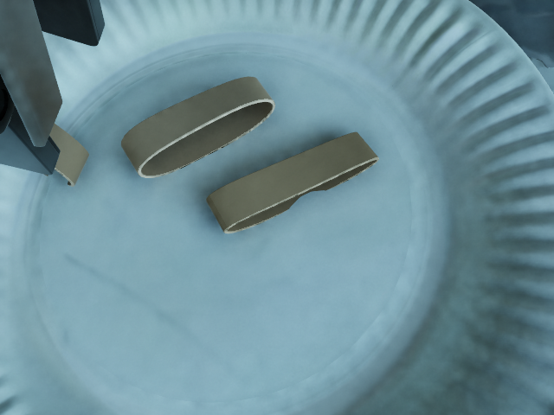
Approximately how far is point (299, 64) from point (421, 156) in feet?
0.194

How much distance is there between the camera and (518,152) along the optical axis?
13.4 centimetres

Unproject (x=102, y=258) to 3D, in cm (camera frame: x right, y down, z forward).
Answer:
(-5.8, 1.7, 14.6)

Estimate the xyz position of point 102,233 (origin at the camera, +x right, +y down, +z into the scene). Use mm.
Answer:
(-60, 9, 150)

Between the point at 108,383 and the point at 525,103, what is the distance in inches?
6.12

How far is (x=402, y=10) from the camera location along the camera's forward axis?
15.9 centimetres

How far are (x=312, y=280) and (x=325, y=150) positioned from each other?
43mm

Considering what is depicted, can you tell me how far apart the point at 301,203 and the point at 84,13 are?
0.083m

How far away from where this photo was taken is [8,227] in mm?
155

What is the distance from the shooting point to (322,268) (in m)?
0.139

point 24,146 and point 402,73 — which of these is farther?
point 402,73

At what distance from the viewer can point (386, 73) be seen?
6.53 inches

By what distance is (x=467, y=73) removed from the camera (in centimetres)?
14.7

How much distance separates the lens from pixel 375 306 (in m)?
0.133

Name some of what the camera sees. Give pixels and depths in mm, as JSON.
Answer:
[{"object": "rubber band", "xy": [208, 116], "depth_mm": 143}]

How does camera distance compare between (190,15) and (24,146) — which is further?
(190,15)

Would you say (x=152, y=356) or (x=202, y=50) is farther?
(x=202, y=50)

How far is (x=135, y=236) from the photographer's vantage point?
14.8cm
